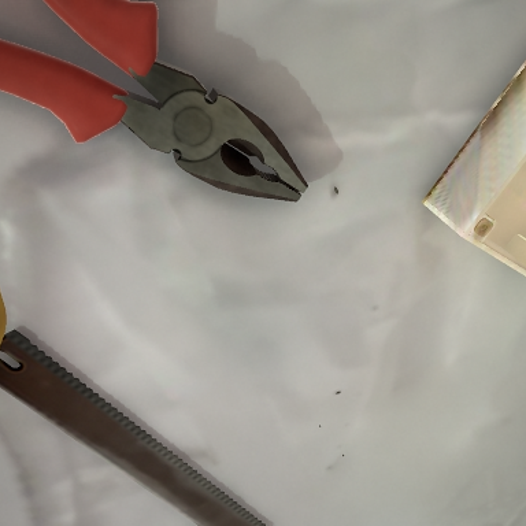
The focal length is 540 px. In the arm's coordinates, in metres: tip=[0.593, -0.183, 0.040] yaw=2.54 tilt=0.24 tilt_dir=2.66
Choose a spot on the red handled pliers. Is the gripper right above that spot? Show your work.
Red handled pliers: pixel (110, 29)
Where the gripper would land: (194, 124)
Offset right in the image ≈ -0.026 m
Offset up in the image ≈ 0.032 m
Image right, in the arm's axes = (cos(yaw), sin(yaw)) = (cos(2.54), sin(2.54)) = (-0.824, 0.566)
Image up, in the arm's axes = (-sin(yaw), cos(yaw)) = (-0.566, -0.824)
Move = offset right × image right + offset up × image up = -0.026 × (-0.824, 0.566) + 0.032 × (-0.566, -0.824) = (0.003, -0.041) m
Goal = tip + move = (0.593, -0.183) + (0.003, -0.041) = (0.596, -0.224) m
Length of the move = √(0.003² + (-0.041)²) = 0.041 m
Lined up (within 0.02 m)? 0.041 ≥ 0.02, so no
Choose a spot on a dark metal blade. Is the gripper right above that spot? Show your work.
Dark metal blade: pixel (37, 381)
Where the gripper would land: (194, 124)
Offset right in the image ≈ -0.075 m
Offset up in the image ≈ -0.112 m
Image right, in the arm's axes = (cos(yaw), sin(yaw)) = (cos(2.54), sin(2.54)) = (-0.824, 0.566)
Image up, in the arm's axes = (-sin(yaw), cos(yaw)) = (-0.566, -0.824)
Move = offset right × image right + offset up × image up = -0.075 × (-0.824, 0.566) + (-0.112) × (-0.566, -0.824) = (0.125, 0.050) m
Goal = tip + move = (0.593, -0.183) + (0.125, 0.050) = (0.718, -0.133) m
Length of the move = √(0.125² + 0.050²) = 0.135 m
Lined up (within 0.02 m)? 0.135 ≥ 0.02, so no
